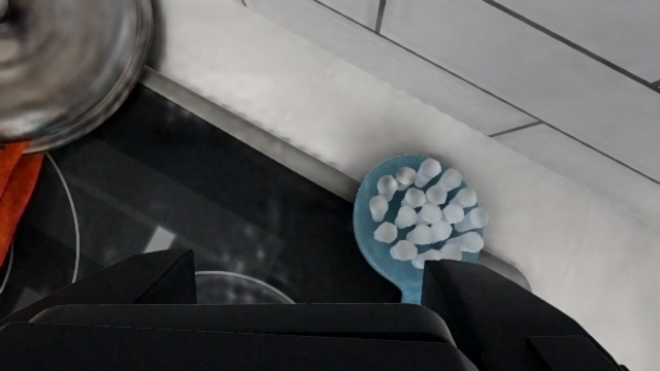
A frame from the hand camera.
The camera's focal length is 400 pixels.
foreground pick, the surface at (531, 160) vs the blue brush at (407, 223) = The blue brush at (407, 223).
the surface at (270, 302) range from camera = 13.9 cm.
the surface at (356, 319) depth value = 2.4 cm.
